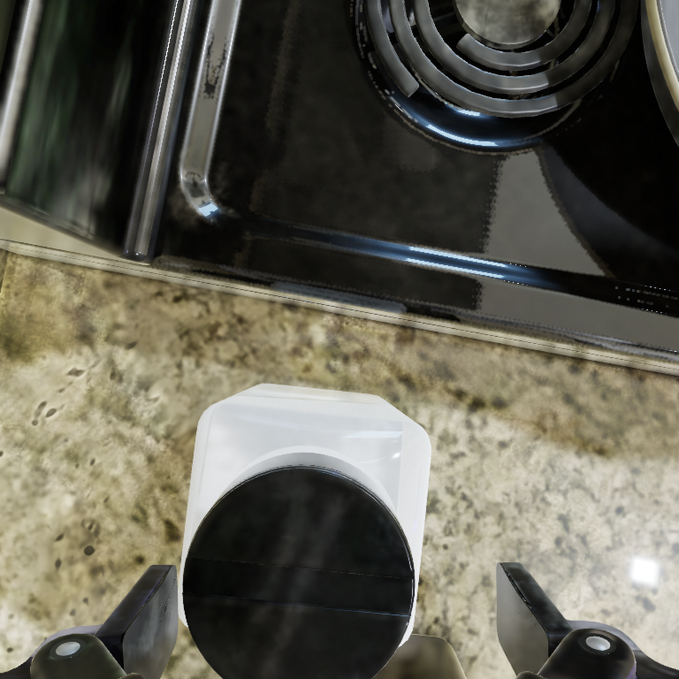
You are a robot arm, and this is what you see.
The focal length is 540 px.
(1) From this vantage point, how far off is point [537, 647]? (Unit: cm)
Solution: 11.5 centimetres.
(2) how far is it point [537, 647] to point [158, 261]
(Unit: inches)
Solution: 7.9 inches.
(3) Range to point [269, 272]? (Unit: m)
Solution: 0.239 metres.
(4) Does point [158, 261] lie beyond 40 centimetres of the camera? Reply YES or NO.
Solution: NO.
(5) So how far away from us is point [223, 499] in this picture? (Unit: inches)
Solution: 5.0 inches.
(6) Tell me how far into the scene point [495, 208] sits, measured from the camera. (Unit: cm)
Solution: 25.1 centimetres.
